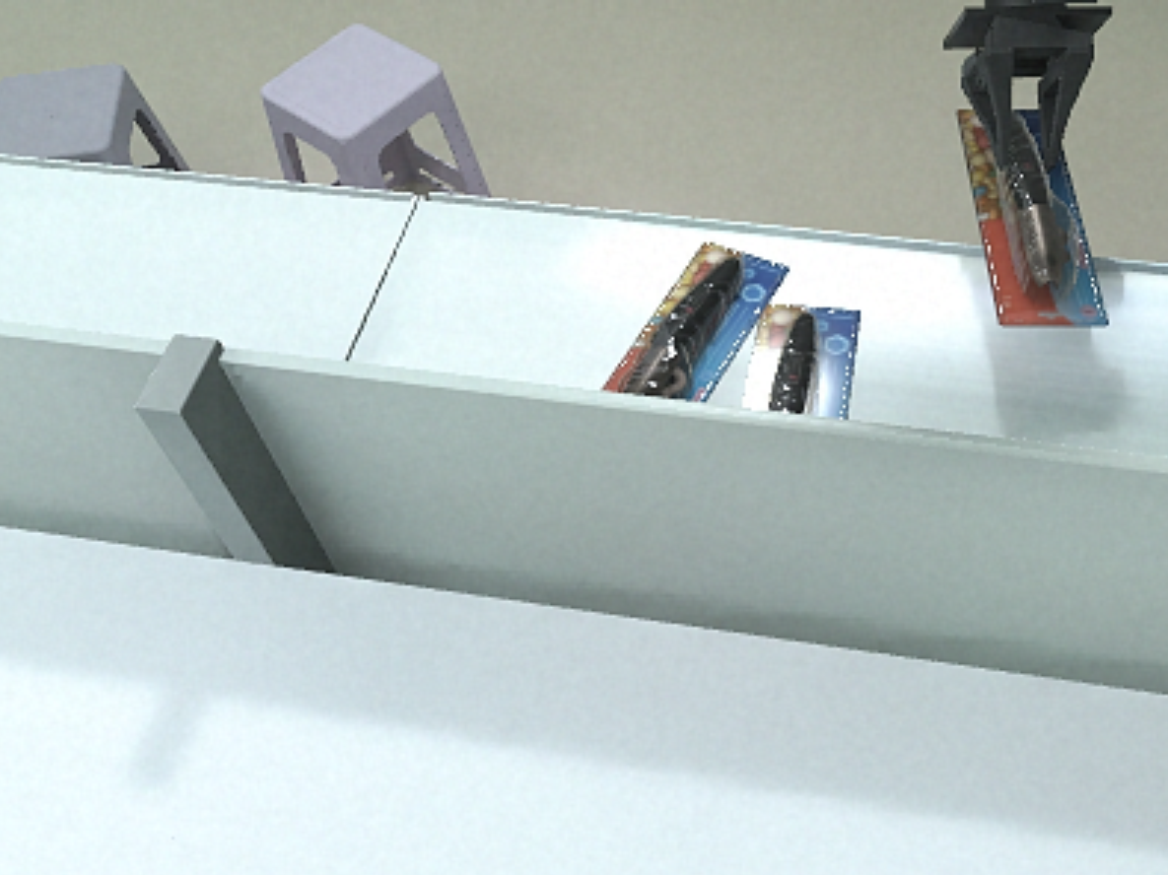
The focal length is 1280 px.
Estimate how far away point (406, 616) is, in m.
0.835
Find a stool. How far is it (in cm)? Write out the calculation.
Pixel: (344, 119)
Edge pixels: (263, 101), (458, 113)
Size in the image = √((458 - 263)² + (113 - 101)²) = 195 px
Actual size ≈ 38.3 cm
Depth = focal length × actual size / size in the image = 1280 × 38.3 / 195 = 251.4 cm
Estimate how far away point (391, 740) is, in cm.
78.7
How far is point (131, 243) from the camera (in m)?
1.042
